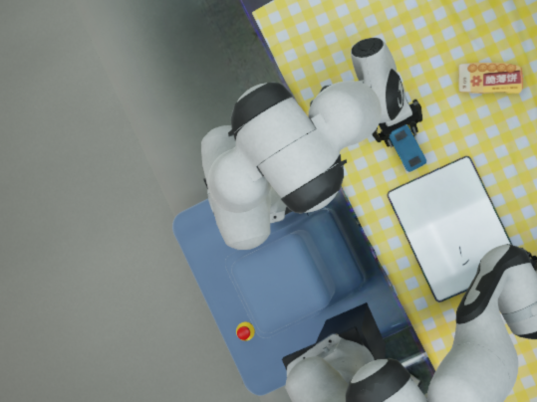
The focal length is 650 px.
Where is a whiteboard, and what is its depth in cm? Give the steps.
Pixel: (467, 224)
Edge pixels: (411, 248), (496, 209)
Size in pixels = sqrt((496 - 411)^2 + (248 - 209)^2) = 94 px
True size: about 23.1 cm
Depth = focal length * true size / size in pixels = 650 * 23.1 / 94 = 159.7 cm
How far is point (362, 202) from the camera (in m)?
1.66
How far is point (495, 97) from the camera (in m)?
1.63
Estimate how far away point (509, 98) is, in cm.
162.5
